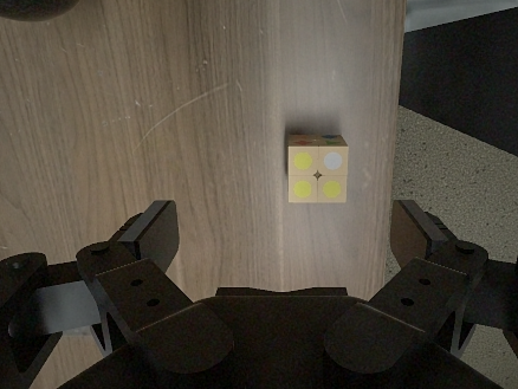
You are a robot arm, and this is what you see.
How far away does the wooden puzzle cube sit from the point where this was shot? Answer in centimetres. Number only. 30.9
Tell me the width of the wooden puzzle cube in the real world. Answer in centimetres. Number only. 4.9
